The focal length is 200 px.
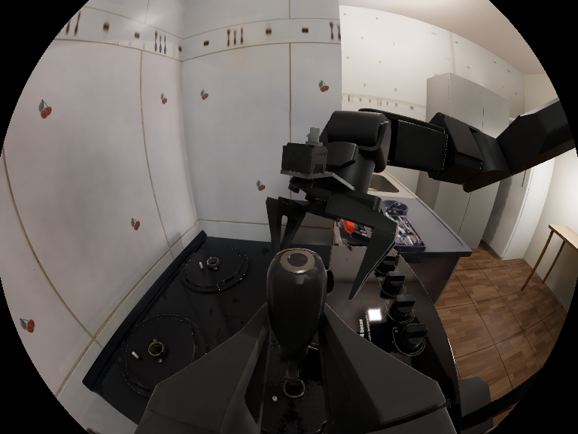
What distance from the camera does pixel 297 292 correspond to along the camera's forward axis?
0.069 metres

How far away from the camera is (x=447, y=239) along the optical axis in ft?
1.947

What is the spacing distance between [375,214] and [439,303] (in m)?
1.669

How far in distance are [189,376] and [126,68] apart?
53.9 cm

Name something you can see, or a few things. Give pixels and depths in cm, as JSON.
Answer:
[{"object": "black stove knob", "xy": [406, 337], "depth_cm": 23.5}]

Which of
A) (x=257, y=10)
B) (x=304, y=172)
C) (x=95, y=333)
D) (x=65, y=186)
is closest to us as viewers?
(x=304, y=172)

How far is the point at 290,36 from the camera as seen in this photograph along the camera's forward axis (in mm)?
390

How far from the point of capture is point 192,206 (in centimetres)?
63.0

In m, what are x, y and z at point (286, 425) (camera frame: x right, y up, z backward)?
(-0.003, -0.244, -0.148)

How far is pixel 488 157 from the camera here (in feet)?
0.741

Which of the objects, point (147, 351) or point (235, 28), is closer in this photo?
point (147, 351)

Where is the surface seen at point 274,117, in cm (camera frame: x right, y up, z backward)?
(-3.9, 26.5, -50.0)

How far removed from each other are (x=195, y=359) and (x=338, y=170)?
319mm

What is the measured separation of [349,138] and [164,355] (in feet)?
1.285

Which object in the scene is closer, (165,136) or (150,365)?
(150,365)

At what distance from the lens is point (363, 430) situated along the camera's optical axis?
1.09 inches

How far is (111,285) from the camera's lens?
0.297 metres

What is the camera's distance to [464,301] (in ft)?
3.777
